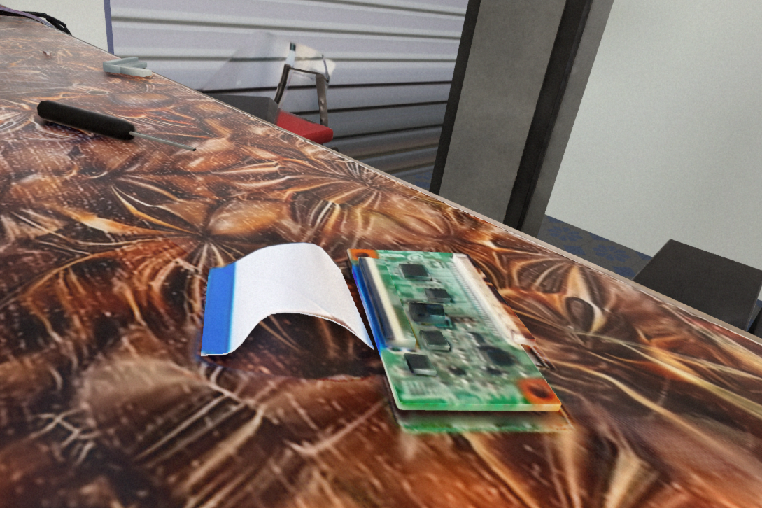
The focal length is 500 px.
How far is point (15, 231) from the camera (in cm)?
13.3
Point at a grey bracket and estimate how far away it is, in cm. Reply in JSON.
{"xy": [122, 68], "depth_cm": 33.0}
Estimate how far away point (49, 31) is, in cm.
47.3
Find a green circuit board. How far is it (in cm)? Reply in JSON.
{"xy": [411, 303], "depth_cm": 11.4}
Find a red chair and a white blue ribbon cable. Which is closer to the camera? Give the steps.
Red chair: at (305, 127), depth ≈ 149.0 cm
White blue ribbon cable: at (319, 281), depth ≈ 11.0 cm
Depths: 11.0 < 149.0
Closer: white blue ribbon cable
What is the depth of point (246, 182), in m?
0.184
